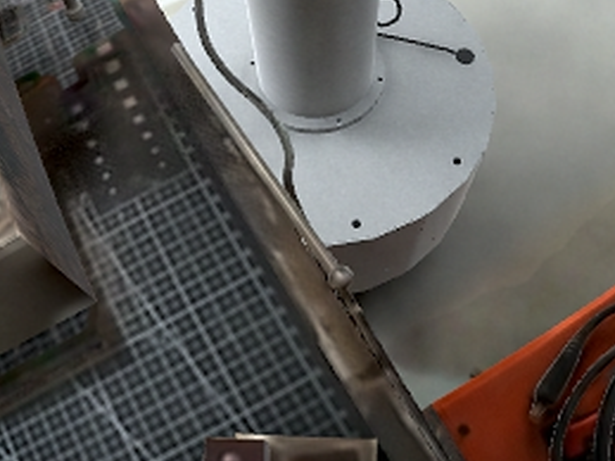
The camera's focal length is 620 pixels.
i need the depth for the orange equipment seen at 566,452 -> 23.1 inches.
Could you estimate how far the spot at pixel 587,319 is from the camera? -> 25.2 inches.
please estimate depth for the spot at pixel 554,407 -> 23.8 inches.
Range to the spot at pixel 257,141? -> 32.0 inches.
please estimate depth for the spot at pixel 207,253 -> 10.3 inches.
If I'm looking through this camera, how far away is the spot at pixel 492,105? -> 32.4 inches.
